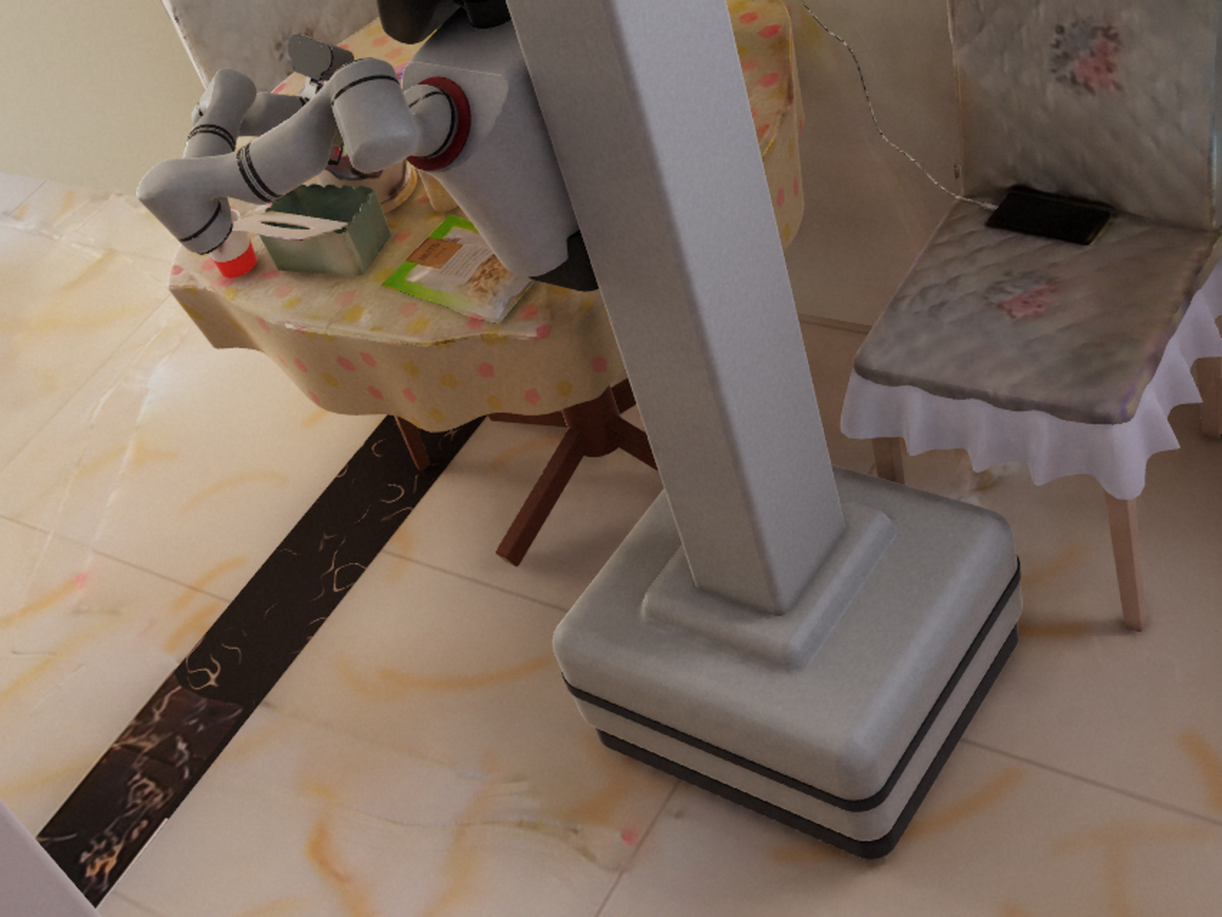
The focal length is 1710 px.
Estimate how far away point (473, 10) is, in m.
2.006
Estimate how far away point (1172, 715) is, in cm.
252.4
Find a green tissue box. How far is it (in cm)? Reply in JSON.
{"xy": [331, 232], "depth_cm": 251.9}
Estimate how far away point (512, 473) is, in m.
3.313
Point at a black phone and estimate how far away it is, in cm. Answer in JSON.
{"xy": [1046, 219], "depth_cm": 261.8}
